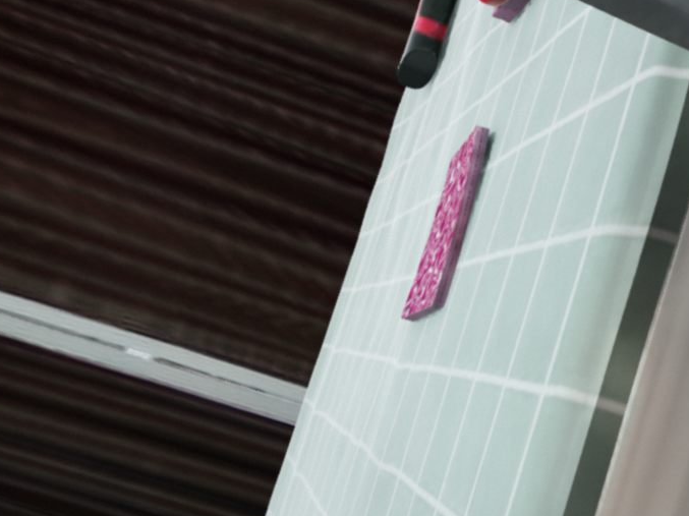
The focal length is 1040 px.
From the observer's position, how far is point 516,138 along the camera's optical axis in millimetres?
435

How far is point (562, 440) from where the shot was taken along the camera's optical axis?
283 millimetres

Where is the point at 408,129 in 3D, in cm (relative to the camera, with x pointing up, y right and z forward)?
(9.9, 5.0, 80.7)

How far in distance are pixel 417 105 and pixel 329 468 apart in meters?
0.30

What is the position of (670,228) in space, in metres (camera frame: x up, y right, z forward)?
(0.008, 0.088, 0.282)

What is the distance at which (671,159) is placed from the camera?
28.4 centimetres

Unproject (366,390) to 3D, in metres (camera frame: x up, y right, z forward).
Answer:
(-0.075, 0.013, 0.594)

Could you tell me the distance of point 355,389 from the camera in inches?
25.07

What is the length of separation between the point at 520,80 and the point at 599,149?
0.15 metres

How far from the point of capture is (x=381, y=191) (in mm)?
845

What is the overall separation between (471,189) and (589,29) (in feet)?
0.38

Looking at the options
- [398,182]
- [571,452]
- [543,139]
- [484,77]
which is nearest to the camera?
[571,452]

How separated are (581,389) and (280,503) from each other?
1.845 ft

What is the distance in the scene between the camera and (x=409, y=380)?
19.08 inches

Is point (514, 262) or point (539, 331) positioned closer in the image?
point (539, 331)

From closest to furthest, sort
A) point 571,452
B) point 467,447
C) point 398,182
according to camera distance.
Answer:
point 571,452 < point 467,447 < point 398,182

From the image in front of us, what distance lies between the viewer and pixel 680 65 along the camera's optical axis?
29.2 centimetres

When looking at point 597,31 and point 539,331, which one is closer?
point 539,331

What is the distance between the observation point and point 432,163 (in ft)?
2.09

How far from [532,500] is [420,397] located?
0.554 ft

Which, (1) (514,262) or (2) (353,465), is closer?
(1) (514,262)

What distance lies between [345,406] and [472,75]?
0.22 metres

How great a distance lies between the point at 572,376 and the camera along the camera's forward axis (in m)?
0.29
